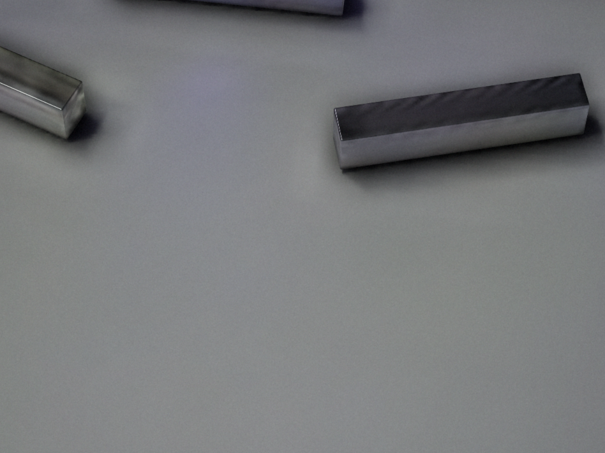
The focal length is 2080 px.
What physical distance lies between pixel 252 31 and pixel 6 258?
8.4cm

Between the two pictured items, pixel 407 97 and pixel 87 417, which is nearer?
pixel 87 417

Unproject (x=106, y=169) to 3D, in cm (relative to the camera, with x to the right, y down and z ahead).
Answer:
(-4.6, -1.3, 48.3)

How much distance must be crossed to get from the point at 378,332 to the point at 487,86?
0.212 feet

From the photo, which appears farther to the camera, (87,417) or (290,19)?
(290,19)

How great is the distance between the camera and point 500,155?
486 mm

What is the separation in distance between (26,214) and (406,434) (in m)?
0.102

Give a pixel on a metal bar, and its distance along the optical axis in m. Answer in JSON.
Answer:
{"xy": [53, 113], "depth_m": 0.479}

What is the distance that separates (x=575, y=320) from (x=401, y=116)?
61mm

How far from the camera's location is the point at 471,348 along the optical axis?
0.459 metres

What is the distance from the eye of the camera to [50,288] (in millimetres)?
467

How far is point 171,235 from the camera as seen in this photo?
18.66 inches

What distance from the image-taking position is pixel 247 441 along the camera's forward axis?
0.447 metres

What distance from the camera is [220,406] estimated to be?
45.1cm

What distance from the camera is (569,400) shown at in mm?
452

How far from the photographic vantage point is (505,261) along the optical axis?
0.471m

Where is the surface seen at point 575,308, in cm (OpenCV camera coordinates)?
(6.1, 1.8, 46.4)
